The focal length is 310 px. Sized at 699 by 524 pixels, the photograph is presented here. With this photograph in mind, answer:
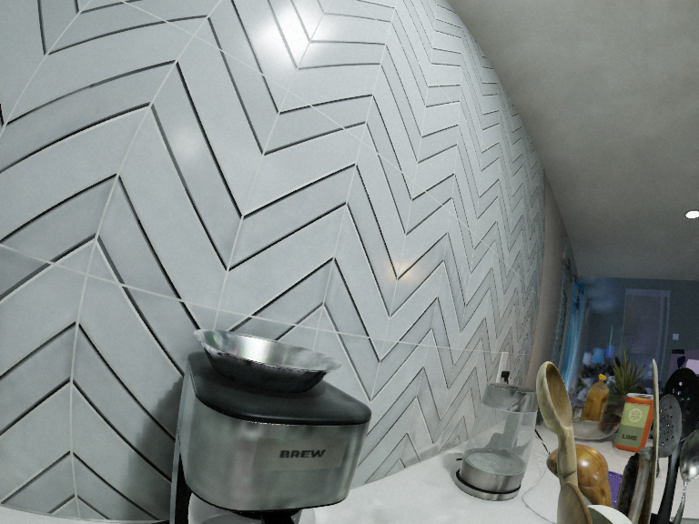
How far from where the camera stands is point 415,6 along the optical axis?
601 mm

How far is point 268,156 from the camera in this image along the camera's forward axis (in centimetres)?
36.2

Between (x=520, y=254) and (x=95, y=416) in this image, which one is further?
(x=520, y=254)

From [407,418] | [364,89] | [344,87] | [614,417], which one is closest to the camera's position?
[344,87]

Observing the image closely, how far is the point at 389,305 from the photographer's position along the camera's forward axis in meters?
0.528

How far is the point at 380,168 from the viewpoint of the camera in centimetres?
50.7

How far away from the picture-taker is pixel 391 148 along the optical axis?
527 millimetres

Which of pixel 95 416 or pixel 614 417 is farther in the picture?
pixel 614 417

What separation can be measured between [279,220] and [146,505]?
405 millimetres

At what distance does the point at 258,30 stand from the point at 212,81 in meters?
0.114

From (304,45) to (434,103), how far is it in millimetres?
363

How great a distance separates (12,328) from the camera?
0.164 metres

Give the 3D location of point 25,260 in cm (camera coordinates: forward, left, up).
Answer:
(17.8, 29.9, 0.1)

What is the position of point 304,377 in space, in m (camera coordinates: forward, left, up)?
(0.225, 0.034, -0.087)

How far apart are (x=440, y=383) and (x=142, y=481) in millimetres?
628

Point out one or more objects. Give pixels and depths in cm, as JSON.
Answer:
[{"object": "glass electric kettle", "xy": [504, 428], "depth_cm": 50.0}, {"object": "wooden spatula", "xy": [656, 419], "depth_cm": 18.1}, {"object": "tall wooden spoon", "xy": [557, 406], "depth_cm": 24.3}, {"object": "metal dish", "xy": [239, 360], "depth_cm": 20.7}]

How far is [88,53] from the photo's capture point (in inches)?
7.62

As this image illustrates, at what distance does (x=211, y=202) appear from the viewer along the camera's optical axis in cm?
31.6
